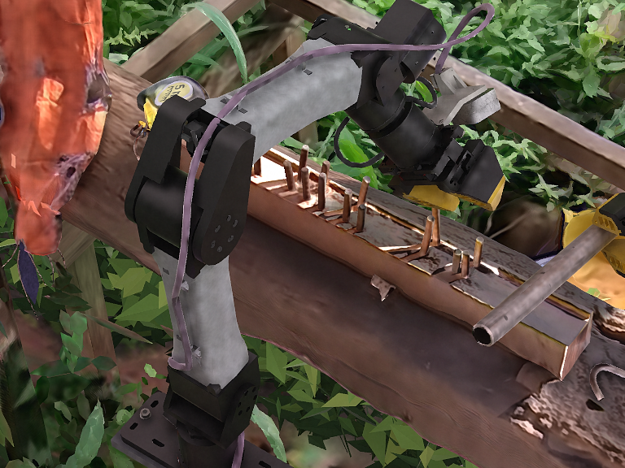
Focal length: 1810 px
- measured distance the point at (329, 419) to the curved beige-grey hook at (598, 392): 92 cm
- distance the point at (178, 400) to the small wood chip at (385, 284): 31 cm
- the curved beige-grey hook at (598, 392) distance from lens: 194 cm
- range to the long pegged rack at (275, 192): 209 cm
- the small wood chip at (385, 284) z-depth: 204 cm
